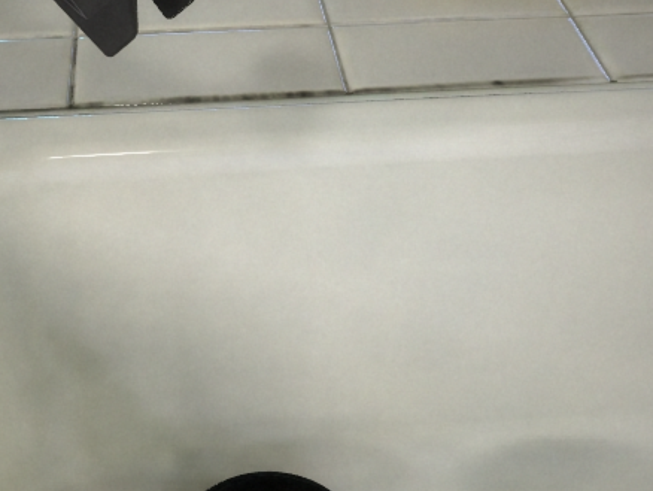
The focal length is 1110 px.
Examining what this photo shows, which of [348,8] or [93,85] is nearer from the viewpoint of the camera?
[93,85]

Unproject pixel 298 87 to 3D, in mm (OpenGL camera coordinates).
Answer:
(-11, 64, -451)

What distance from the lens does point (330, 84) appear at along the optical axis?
45.3 centimetres

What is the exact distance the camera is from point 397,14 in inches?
19.75

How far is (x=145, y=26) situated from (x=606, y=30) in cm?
20.2

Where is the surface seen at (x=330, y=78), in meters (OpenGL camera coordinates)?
(0.001, 0.068, -0.457)

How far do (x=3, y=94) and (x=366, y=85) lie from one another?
0.15 meters

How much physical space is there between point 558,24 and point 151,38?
7.07 inches

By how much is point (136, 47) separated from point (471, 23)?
148 mm

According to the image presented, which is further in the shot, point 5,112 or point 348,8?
point 348,8

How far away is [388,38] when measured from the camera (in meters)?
0.48

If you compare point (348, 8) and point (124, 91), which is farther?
point (348, 8)

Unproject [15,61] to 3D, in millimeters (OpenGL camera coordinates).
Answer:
(-129, 76, -458)

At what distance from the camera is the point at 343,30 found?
0.49 meters

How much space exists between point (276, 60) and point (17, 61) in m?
0.11

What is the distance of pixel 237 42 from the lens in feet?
1.56

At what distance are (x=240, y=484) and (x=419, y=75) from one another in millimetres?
188

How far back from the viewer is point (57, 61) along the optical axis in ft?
1.51

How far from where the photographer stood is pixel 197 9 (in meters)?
0.50

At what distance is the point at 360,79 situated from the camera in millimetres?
457

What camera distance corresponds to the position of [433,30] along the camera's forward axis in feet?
1.61
